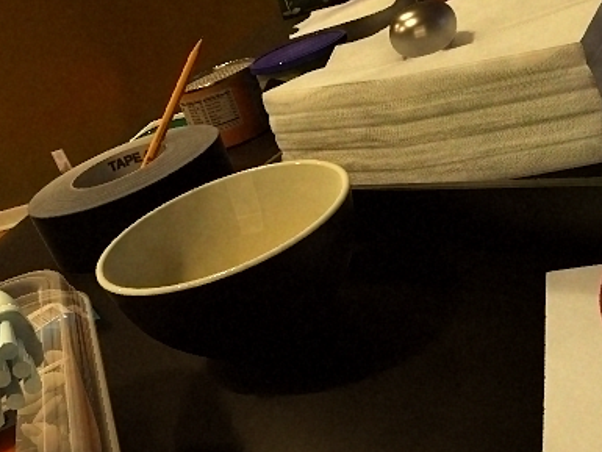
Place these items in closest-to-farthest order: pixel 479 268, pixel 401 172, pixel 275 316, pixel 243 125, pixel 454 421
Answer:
1. pixel 454 421
2. pixel 275 316
3. pixel 479 268
4. pixel 401 172
5. pixel 243 125

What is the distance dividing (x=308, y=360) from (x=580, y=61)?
160 mm

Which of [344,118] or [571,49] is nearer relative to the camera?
[571,49]

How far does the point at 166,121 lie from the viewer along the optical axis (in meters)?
0.55

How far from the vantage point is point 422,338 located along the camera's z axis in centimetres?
28.3

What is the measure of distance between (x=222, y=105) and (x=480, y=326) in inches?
16.35

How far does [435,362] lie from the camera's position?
267mm

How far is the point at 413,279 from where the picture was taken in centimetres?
33.0

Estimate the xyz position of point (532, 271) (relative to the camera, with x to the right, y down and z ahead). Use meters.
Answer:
(0.100, 0.020, 0.303)

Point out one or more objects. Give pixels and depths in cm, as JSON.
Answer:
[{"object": "bowl", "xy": [218, 255], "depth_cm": 34.7}]

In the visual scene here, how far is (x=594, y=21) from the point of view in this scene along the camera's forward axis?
28.6 centimetres

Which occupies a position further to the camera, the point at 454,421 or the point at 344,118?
the point at 344,118

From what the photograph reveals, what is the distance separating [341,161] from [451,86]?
0.07 meters

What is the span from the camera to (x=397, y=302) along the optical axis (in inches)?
12.40

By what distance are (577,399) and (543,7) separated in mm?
237

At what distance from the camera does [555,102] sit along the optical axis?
11.32 inches

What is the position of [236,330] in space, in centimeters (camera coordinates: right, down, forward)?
(-2.4, 4.0, 25.7)

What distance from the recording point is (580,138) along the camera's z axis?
0.938 feet
